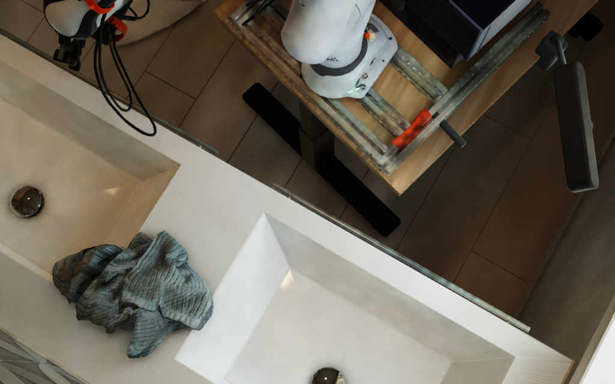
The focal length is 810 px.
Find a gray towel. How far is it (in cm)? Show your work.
Position in the image: (132, 280)
Edge pixels: (77, 320), (189, 266)
Span in the image = √((189 - 77)² + (320 - 266)²) = 124 px
True span ≈ 22.6 cm
Depth = focal length × true span / span in the image = 810 × 22.6 / 124 = 147.6 cm
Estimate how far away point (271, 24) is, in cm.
186.4
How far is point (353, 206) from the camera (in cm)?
238.8
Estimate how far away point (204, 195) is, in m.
1.616
